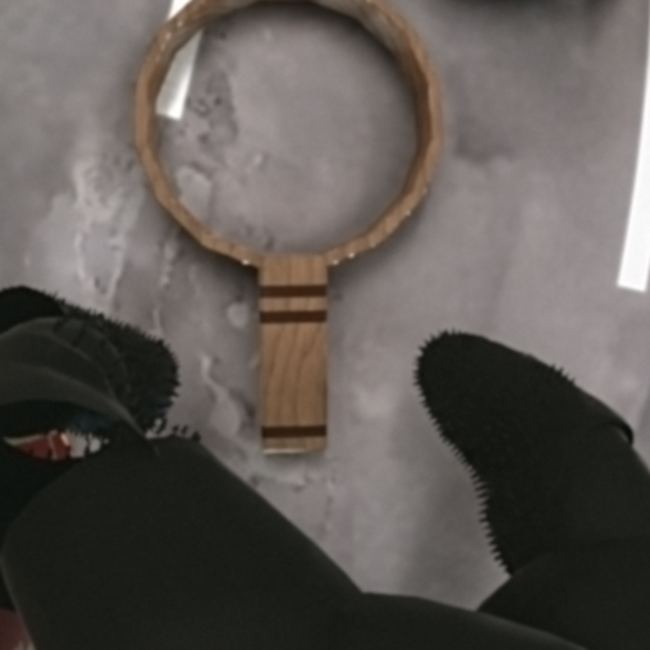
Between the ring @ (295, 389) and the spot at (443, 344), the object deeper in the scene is the ring @ (295, 389).
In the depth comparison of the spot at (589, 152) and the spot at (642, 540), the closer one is the spot at (642, 540).
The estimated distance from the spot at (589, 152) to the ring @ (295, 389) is eleven centimetres.
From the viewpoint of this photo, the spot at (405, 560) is eighteen centimetres away.
